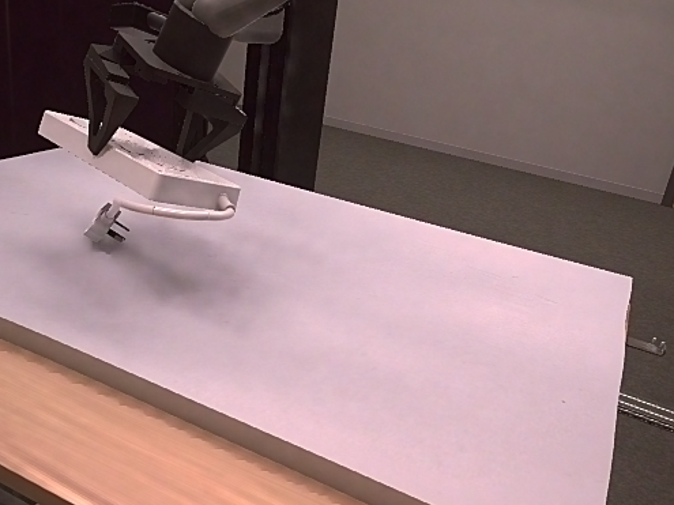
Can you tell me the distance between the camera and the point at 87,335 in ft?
1.726

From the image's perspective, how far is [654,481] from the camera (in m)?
1.461

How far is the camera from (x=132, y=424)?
0.468 meters

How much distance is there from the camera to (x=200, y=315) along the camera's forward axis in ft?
1.911

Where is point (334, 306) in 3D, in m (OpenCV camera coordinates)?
(-0.002, 0.052, 0.632)

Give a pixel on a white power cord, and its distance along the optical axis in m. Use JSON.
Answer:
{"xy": [110, 213], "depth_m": 0.637}

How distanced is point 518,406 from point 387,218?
40.9cm

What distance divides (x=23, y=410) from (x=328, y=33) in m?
0.836

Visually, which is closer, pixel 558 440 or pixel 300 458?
pixel 300 458

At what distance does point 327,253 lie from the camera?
74.8 centimetres

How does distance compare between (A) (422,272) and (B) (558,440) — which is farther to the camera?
(A) (422,272)

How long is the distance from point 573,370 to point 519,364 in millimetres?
48

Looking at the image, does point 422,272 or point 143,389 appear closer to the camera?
point 143,389

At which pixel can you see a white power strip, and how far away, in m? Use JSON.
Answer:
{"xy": [158, 172], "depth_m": 0.526}

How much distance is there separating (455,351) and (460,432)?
4.52 inches

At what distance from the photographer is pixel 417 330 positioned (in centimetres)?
60.9

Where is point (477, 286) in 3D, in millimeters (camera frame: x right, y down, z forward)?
(152, 37, 716)

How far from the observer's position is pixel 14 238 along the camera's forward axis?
0.672 m

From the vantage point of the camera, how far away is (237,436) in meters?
0.459
